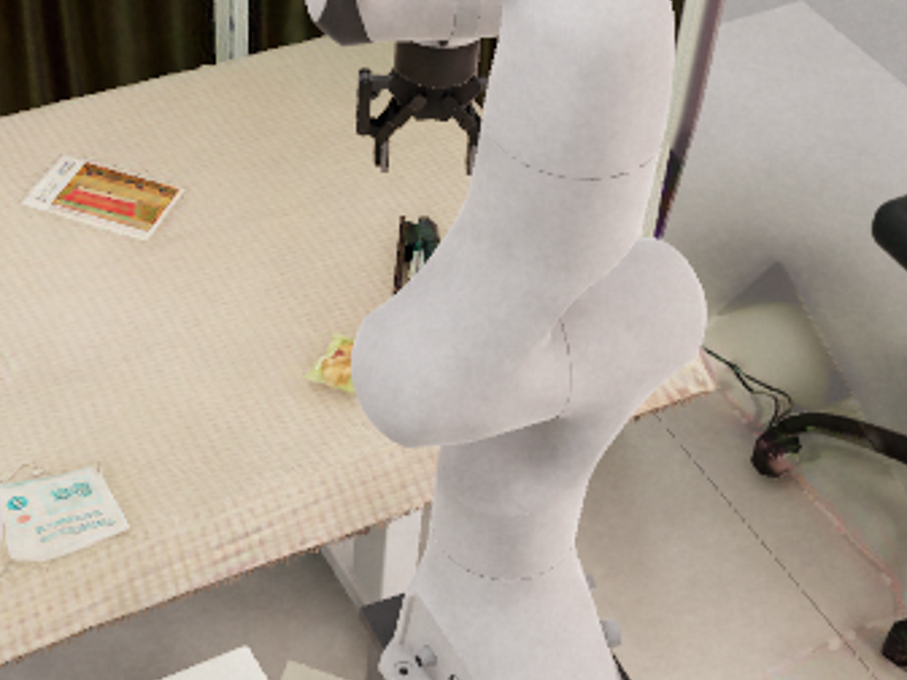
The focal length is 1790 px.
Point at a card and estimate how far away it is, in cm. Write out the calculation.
Pixel: (136, 217)
Edge pixels: (41, 181), (167, 215)
Span in pixels = √((167 - 41)² + (215 - 181)²) = 131 px
Real span ≈ 14.1 cm
Depth = focal length × real span / span in pixels = 1790 × 14.1 / 131 = 192.7 cm
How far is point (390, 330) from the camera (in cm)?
116.2
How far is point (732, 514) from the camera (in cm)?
248.2
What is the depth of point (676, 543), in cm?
243.8
